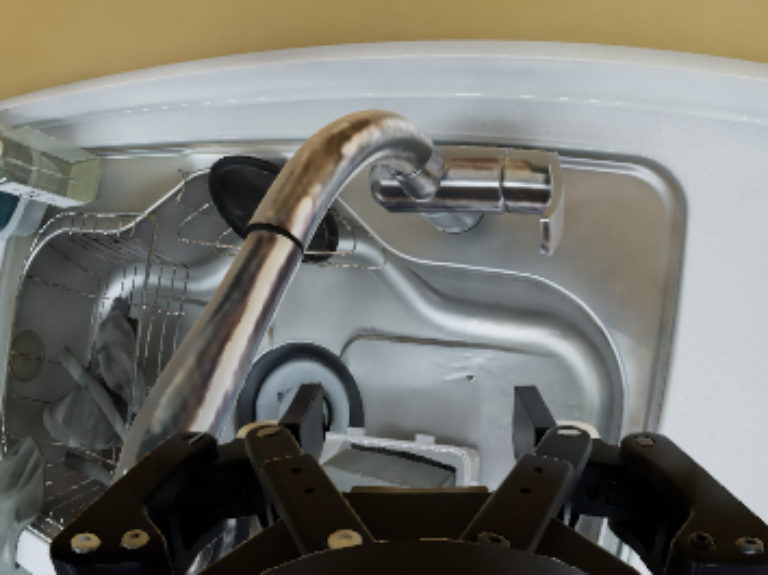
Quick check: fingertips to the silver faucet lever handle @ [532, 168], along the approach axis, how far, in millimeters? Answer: Roughly 206 millimeters.
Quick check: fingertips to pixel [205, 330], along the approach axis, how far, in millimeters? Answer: Roughly 35 millimeters.
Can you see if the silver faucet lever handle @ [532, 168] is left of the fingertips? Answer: No.
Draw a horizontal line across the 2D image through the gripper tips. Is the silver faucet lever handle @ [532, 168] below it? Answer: No.
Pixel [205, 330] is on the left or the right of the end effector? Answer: Left.
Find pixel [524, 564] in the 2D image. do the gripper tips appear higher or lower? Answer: Higher.
